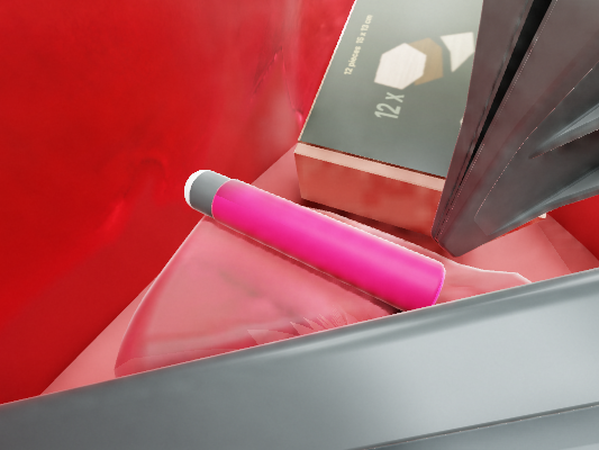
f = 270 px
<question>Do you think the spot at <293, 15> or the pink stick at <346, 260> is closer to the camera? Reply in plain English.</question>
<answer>Should be the pink stick at <346, 260>.</answer>
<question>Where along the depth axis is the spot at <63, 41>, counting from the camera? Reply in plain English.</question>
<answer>About 7.2 centimetres.</answer>
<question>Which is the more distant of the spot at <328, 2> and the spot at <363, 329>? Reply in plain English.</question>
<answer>That's the spot at <328, 2>.</answer>
